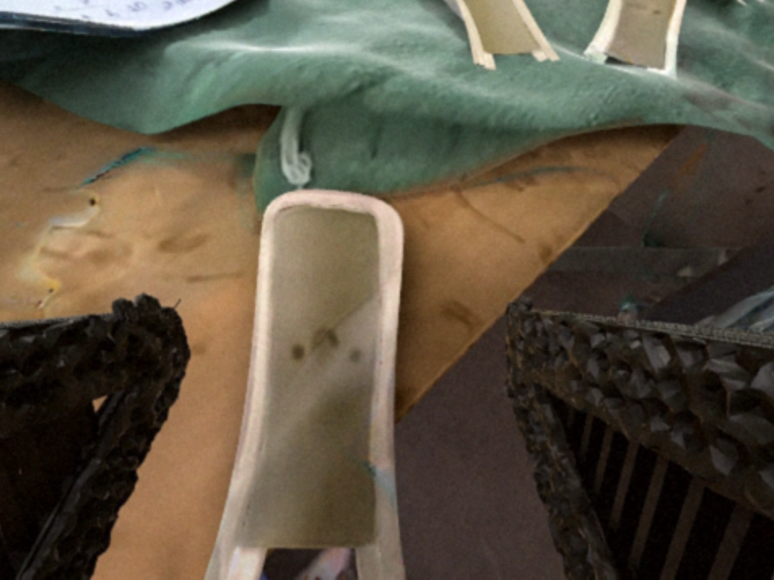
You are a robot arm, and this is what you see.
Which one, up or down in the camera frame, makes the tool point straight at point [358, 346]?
Down.

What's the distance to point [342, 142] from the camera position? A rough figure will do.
About 0.17 m.

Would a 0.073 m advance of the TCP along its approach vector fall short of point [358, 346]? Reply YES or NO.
NO.

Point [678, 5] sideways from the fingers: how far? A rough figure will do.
Right 0.20 m.

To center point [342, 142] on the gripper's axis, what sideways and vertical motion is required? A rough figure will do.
Left 0.01 m, up 0.04 m.

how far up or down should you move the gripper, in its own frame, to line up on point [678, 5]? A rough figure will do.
Up 0.11 m.

